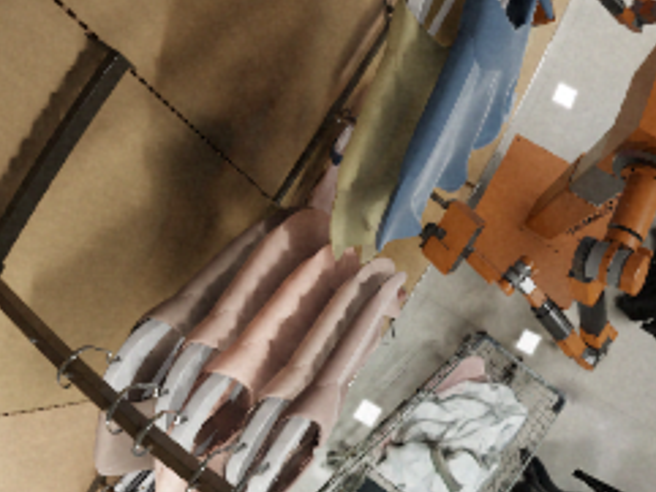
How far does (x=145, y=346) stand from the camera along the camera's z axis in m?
0.58

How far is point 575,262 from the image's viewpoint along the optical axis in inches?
37.51

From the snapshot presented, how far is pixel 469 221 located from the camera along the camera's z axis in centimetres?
118.8

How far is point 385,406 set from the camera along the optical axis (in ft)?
7.81

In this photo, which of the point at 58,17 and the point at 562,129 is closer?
the point at 58,17

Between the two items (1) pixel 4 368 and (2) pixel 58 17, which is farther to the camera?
(1) pixel 4 368

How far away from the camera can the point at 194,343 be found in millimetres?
579

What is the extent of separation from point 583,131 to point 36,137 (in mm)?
2495

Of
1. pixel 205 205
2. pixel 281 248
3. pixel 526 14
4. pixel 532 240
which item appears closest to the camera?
pixel 526 14

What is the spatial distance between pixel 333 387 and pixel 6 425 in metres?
0.61

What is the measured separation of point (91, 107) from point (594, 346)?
1168 mm

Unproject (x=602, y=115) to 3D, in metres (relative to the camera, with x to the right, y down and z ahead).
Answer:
(1.390, -0.601, 2.400)

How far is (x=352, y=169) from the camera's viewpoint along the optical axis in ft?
1.81

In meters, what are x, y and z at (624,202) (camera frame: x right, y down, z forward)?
(0.564, -0.063, 0.916)

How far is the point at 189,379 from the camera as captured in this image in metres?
0.57

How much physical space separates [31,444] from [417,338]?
5.855ft

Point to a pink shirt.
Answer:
[186, 362]

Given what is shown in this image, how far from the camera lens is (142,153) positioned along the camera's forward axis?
74.1 cm

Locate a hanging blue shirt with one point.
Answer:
(491,25)
